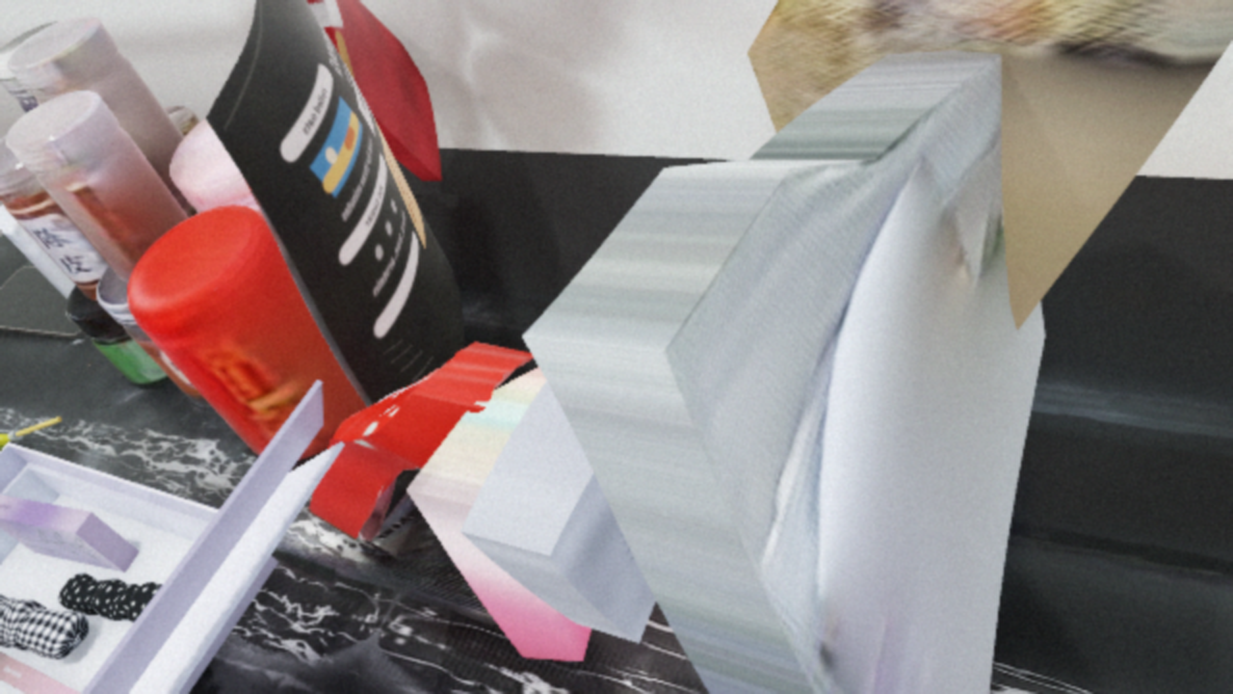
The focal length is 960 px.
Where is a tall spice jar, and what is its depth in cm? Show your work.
Location: (45, 139)
Opposite edges: (63, 209), (137, 146)
Size in the image = √((137 - 63)² + (209 - 146)²) = 97 px
Actual size ≈ 5.9 cm
Depth = focal length · actual size / size in the image = 960 · 5.9 / 97 = 58.4 cm
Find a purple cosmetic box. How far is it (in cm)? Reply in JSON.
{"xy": [83, 538], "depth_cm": 60.1}
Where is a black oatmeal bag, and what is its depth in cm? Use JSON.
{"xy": [322, 141], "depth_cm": 50.0}
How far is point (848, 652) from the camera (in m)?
0.305
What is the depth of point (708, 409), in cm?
24.1
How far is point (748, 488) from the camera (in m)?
0.259
